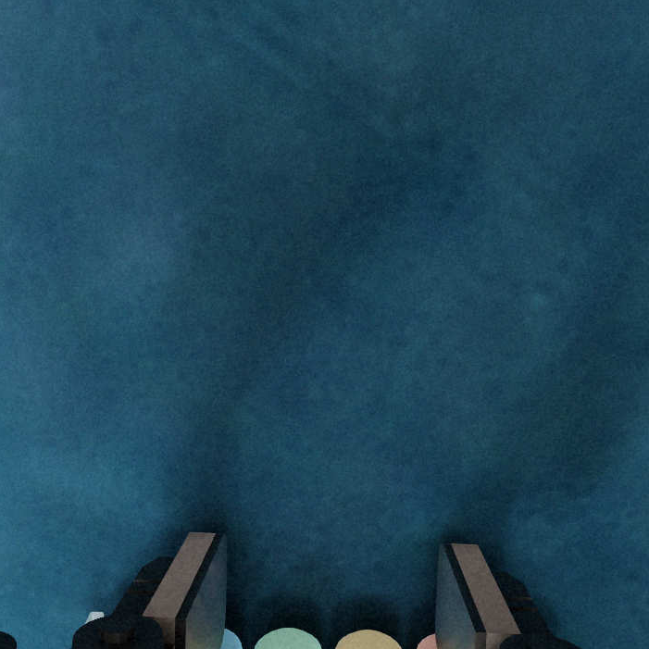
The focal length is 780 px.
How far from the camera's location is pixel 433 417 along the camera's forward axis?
5.64 inches

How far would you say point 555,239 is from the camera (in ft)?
0.434

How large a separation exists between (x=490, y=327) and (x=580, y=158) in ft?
0.105

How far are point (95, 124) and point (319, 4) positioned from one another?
4.2 centimetres

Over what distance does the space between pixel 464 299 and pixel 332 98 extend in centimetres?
4.1

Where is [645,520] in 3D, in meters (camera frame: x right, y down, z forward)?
(0.061, 0.037, 0.149)

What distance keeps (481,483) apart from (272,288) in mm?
54

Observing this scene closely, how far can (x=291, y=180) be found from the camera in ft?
0.428

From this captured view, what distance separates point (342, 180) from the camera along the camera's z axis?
130 millimetres

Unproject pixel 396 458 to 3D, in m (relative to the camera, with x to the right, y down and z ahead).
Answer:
(0.014, 0.025, 0.146)

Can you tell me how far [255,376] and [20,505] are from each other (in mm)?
55

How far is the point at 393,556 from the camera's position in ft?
0.501

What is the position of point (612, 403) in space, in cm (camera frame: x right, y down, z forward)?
(5.2, 1.4, 14.1)

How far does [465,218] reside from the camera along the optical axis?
132mm

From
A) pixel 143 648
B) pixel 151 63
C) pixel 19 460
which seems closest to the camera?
pixel 143 648

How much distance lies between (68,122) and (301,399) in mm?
63

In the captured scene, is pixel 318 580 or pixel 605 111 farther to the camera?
pixel 318 580

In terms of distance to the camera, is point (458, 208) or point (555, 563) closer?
point (458, 208)

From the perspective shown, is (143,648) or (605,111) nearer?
(143,648)

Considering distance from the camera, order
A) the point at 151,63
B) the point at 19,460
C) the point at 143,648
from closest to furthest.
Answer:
the point at 143,648, the point at 151,63, the point at 19,460

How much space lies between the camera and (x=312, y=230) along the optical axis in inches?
5.24

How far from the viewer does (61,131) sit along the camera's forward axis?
0.129 metres

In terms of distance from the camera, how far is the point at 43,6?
0.404ft
